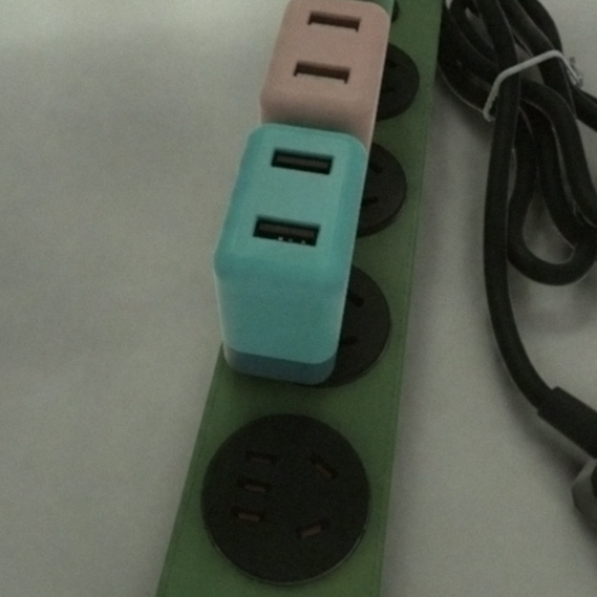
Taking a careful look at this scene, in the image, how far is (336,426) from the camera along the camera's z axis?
0.17m

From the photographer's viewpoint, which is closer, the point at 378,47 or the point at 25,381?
the point at 378,47

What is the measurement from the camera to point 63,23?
11.18 inches

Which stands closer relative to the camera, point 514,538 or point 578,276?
point 514,538

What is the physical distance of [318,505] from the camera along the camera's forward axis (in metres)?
0.16

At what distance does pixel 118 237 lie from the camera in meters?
0.23

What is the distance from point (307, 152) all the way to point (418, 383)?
8.7cm

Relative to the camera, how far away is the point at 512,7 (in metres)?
0.26

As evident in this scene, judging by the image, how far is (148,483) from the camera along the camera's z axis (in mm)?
192

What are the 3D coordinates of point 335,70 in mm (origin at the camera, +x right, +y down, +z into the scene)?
(8, -52, 163)

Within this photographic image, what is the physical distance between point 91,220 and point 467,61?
14.4 centimetres

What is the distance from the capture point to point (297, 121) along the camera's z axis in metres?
0.16

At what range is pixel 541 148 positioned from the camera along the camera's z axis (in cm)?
23.6

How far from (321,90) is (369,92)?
0.01 meters

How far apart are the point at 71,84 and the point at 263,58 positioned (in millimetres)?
73

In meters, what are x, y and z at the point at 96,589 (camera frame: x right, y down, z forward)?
(-0.049, 0.071, 0.178)

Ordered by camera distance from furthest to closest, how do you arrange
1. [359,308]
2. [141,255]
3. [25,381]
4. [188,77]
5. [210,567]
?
[188,77]
[141,255]
[25,381]
[359,308]
[210,567]
